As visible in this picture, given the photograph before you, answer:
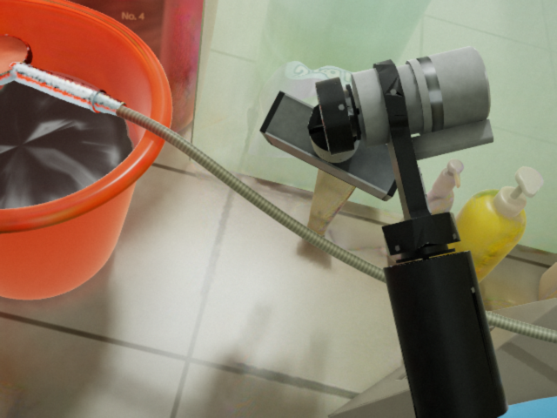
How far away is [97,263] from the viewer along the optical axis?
78.7cm

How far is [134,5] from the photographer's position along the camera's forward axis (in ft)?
2.501

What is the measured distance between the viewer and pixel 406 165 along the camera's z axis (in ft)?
1.394

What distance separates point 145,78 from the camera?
27.44 inches

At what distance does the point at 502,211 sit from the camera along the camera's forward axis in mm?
814

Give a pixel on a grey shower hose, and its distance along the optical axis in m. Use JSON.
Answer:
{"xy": [226, 176], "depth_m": 0.630}

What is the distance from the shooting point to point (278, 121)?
1.926ft

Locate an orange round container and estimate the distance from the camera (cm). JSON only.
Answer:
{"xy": [41, 240], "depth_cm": 62.9}

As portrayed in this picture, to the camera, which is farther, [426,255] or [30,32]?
[30,32]

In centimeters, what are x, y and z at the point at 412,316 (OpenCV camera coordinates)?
(9.0, 7.2, 41.1)

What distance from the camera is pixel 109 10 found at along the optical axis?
2.506ft

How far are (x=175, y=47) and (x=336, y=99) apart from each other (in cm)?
48.4

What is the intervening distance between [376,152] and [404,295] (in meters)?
0.197

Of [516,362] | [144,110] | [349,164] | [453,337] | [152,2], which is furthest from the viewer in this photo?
[152,2]

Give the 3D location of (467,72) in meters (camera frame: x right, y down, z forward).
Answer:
(0.129, -0.093, 0.418)

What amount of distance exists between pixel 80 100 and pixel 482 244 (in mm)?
547

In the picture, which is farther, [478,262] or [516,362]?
[478,262]

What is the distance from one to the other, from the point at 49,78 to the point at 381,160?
0.371 m

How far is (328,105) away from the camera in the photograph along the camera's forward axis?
427 mm
